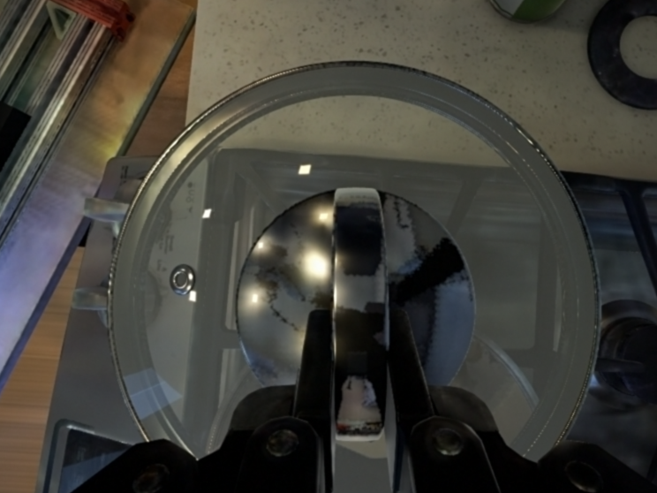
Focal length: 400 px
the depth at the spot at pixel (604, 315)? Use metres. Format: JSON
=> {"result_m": 0.356}
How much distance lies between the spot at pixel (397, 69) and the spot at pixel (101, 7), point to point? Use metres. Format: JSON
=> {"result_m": 0.521}
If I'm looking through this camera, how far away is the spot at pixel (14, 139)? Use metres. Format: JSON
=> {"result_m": 0.471}
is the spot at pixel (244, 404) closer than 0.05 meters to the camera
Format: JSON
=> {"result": false}
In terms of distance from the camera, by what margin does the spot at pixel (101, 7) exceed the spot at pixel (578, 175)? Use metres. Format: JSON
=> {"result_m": 0.194}
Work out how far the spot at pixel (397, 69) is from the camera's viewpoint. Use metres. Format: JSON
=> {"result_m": 0.144}
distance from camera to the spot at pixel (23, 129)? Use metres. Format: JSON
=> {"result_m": 0.475}
